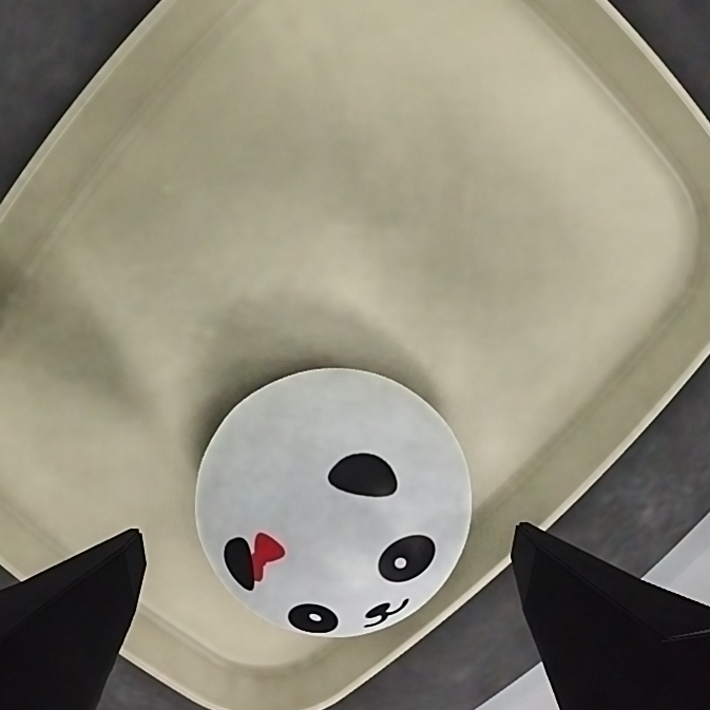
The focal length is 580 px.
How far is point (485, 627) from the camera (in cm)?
18.2
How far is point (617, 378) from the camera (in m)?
0.153
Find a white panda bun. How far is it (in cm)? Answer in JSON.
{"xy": [357, 484], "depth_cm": 11.4}
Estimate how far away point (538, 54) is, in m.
0.131
